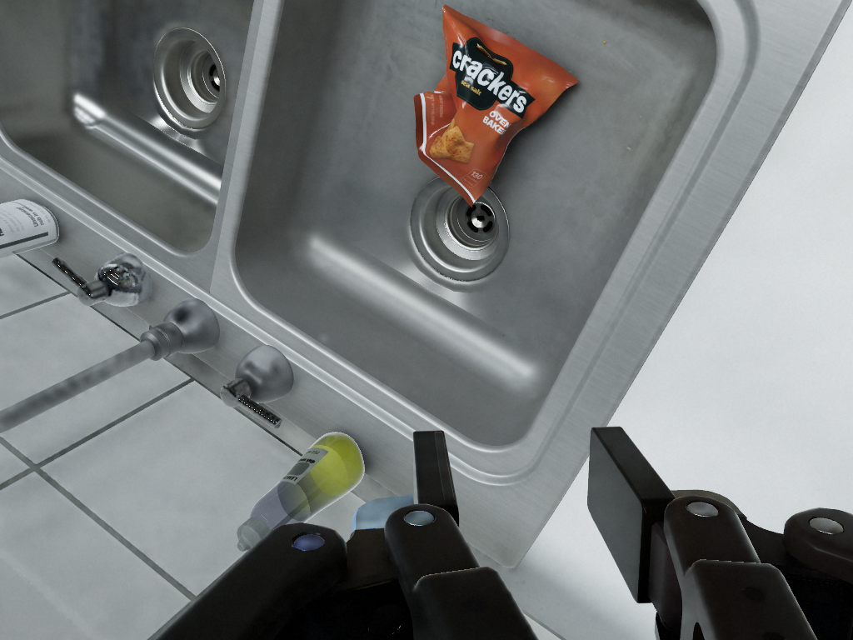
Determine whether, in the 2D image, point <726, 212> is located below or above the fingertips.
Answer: above
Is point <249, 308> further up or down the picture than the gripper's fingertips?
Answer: up
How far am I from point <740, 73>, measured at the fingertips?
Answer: 40.6 centimetres
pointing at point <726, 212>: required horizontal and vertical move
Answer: right: 20.0 centimetres; up: 1.9 centimetres
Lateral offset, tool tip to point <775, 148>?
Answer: right: 22.1 centimetres
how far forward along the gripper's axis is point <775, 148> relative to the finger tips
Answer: 32.6 centimetres
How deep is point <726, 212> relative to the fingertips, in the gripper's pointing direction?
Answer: 34.1 centimetres
